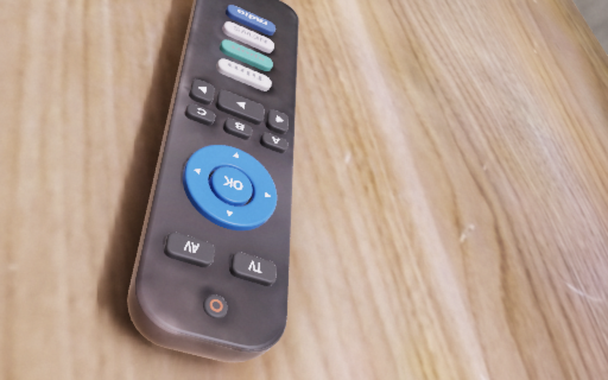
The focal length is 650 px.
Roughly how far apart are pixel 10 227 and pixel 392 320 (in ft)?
0.367

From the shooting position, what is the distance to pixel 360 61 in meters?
0.277

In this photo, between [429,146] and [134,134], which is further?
[429,146]

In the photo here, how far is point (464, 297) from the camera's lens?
0.222m

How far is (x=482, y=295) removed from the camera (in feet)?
0.746

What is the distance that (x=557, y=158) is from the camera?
1.023 feet

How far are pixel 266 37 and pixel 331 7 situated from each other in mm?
80

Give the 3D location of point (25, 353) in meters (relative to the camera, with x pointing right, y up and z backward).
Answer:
(-0.061, -0.036, -0.142)

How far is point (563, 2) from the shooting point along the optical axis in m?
0.444

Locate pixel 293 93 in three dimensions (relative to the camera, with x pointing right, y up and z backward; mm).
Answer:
(-3, 31, -211)

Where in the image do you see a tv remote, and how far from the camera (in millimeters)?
(244, 108), 191 millimeters

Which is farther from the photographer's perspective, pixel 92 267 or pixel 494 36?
pixel 494 36

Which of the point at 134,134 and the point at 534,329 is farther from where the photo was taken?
the point at 534,329

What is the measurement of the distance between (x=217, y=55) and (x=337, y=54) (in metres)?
0.081

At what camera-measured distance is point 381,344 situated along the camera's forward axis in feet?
0.631

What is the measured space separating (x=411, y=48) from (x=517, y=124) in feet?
0.207

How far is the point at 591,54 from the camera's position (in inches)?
16.31

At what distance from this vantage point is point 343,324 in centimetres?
19.0
